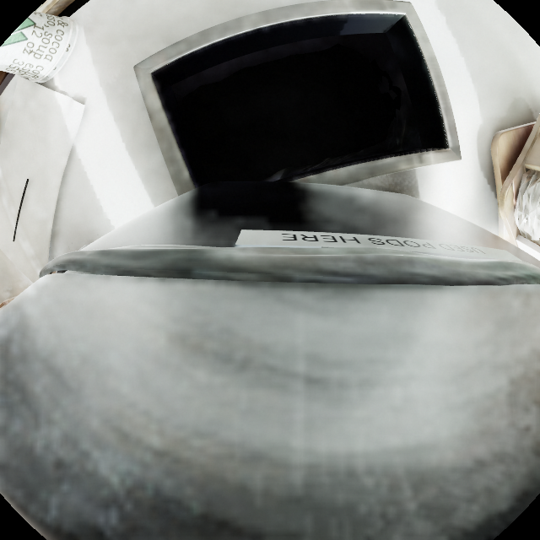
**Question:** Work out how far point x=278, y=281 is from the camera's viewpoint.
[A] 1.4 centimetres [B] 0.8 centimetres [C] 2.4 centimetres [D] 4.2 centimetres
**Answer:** [D] 4.2 centimetres

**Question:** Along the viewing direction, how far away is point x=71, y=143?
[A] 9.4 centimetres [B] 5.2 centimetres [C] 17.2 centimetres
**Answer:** [C] 17.2 centimetres

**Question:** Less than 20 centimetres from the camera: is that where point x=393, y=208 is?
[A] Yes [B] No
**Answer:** [A] Yes

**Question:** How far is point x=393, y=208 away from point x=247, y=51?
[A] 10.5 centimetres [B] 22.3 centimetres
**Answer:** [B] 22.3 centimetres

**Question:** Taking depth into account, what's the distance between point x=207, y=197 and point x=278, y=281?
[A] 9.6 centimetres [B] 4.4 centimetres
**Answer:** [A] 9.6 centimetres

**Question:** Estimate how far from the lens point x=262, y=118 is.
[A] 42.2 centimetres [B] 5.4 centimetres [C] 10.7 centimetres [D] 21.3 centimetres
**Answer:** [A] 42.2 centimetres

